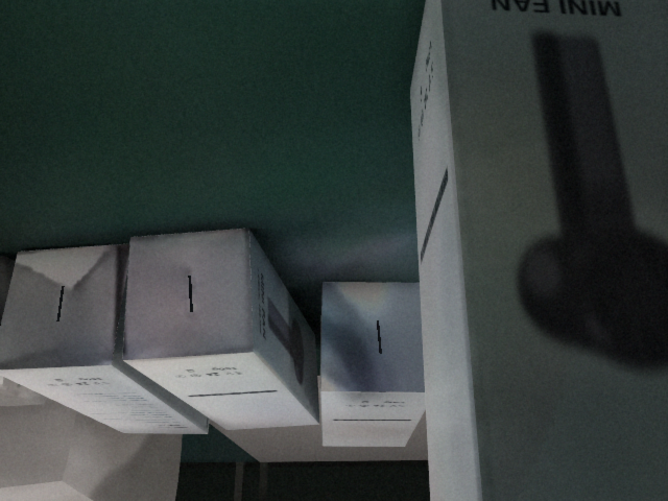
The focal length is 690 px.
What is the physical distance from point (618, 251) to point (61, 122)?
0.23m

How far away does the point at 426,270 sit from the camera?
216 millimetres

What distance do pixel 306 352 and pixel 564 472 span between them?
1.146ft

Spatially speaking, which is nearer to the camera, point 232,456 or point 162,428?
point 162,428

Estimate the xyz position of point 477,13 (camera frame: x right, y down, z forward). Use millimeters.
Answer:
(41, -67, 196)

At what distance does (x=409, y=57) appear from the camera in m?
0.25

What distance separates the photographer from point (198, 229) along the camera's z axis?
0.38 m

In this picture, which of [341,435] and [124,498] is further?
[124,498]

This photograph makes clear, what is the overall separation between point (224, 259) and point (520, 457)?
0.25 metres

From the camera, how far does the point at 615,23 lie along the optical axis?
0.650 ft

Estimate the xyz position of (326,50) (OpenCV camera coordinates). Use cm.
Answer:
(-0.3, -7.2, 25.0)

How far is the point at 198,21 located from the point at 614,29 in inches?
5.24

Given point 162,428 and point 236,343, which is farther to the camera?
point 162,428

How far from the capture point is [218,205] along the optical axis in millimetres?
352

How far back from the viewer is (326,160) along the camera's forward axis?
12.37 inches

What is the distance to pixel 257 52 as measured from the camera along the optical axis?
0.822 feet

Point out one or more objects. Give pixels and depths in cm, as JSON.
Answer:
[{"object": "box", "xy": [183, 288], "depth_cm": 36.4}]

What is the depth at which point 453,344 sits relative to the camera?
170 millimetres
